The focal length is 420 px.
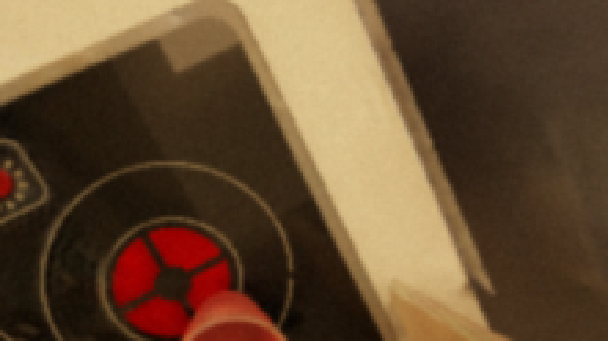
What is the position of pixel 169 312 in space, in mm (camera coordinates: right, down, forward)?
(-62, 68, 181)

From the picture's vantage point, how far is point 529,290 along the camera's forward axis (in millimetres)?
425

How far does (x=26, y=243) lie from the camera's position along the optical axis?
6.69 inches

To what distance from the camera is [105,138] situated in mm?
178

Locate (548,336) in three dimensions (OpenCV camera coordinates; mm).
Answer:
(263, 187, 428)

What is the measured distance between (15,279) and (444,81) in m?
0.375

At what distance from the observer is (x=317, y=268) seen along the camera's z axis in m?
0.197

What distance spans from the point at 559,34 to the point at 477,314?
195 millimetres

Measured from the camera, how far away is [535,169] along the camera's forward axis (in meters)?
0.356

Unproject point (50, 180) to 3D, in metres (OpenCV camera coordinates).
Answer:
(-0.105, 0.007, 0.173)

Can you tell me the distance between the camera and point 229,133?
0.190 meters

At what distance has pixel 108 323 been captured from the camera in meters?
0.176

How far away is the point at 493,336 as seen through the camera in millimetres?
134

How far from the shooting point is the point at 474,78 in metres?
0.378
